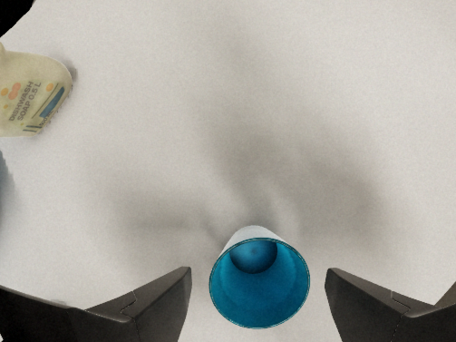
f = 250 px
Q1. how far sideways is the cream bottle seen at (22, 95) from the tool tip
a. 0.14 m left
b. 0.14 m right
A1. a

Q2. how far sideways is the spot at (452, 192) from the tool tip
a. 0.15 m right
b. 0.15 m left
A2. a

Q3. how far sideways is the spot at (46, 18) from the tool tip
a. 0.17 m left
b. 0.17 m right
A3. a

Q4. My hand camera: how far up or down to the cream bottle seen at (22, 95) from my aim?
a. 0.09 m up
b. 0.09 m down
A4. a

Q5. Quick one: in the hand's frame, is the spot at (46, 18) up or down from the tool line, and how far?
a. 0.18 m up
b. 0.18 m down
A5. a

Q6. Tell me how much farther the gripper must advance to line up with the blue cup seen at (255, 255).
a. 0.04 m
b. 0.01 m
c. 0.02 m
A6. a

